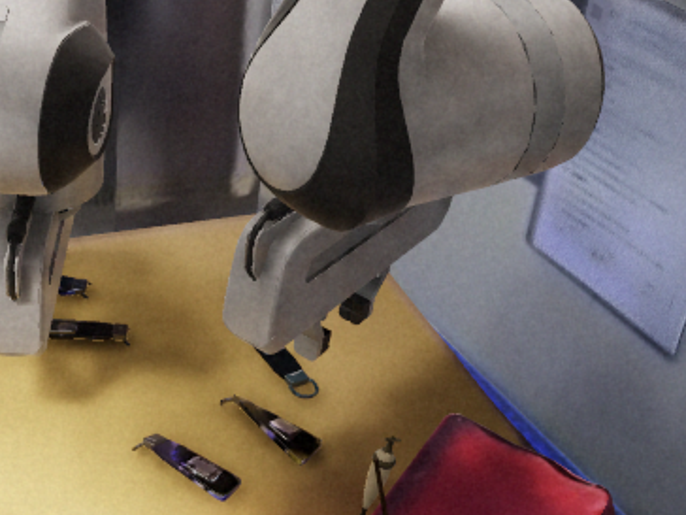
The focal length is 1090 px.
Comparing the spot at pixel (x=114, y=361) with the spot at pixel (x=375, y=493), the nearer to the camera is the spot at pixel (x=375, y=493).
The distance between the lens and the spot at pixel (x=460, y=251) is 1382 mm.
The distance between the camera and the spot at pixel (x=498, y=110) comes out to 477 mm.
The spot at pixel (x=317, y=459) has a depth from the camera of 721 mm.
The spot at pixel (x=605, y=353) sits 1198 mm from the camera.
